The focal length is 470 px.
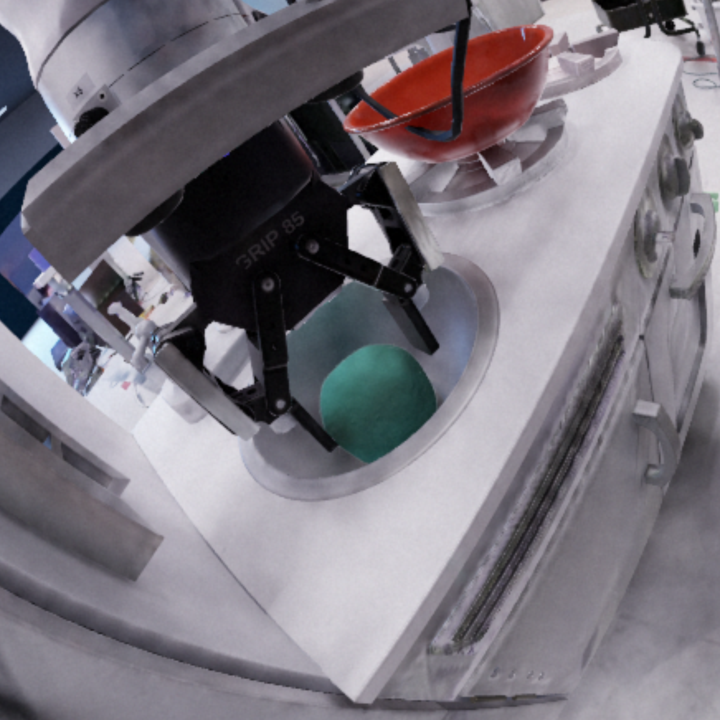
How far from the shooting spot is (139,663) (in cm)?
8.5

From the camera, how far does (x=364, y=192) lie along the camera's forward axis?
20.3cm

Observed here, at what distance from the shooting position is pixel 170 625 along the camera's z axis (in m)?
0.107

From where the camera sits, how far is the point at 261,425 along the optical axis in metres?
0.272

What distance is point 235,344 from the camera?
304mm

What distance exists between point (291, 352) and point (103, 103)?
0.204 metres

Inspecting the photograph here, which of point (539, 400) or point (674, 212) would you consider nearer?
point (539, 400)

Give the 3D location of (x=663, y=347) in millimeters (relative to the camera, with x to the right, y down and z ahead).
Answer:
(223, -6, 292)

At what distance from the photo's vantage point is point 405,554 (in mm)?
157

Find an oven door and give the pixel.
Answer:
[691,324]

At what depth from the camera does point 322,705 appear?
123 millimetres

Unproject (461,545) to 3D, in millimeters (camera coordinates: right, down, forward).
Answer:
(33, 65, 149)

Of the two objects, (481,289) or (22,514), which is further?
(481,289)

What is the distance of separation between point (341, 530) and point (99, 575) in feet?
0.325

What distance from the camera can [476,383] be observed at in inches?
7.37

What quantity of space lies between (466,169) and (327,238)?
14.6 centimetres

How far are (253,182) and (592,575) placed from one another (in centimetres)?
32.6

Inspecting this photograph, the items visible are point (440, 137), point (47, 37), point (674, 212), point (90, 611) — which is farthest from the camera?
point (674, 212)
